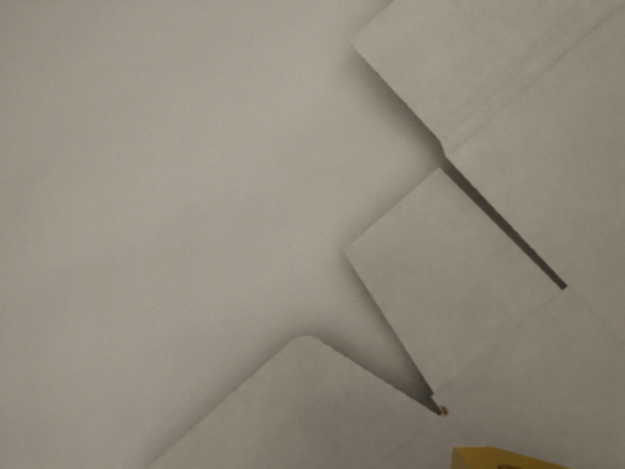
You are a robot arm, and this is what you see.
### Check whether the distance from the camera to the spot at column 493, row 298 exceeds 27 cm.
No

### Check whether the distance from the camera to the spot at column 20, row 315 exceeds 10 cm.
Yes

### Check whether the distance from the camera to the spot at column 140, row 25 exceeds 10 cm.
Yes

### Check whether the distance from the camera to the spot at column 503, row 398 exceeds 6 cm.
Yes

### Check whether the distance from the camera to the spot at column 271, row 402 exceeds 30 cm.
No

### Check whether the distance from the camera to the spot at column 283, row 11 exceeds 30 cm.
No

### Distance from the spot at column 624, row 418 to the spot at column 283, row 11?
Roughly 15.9 cm

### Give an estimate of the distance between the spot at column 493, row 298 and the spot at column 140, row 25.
Roughly 17.8 cm

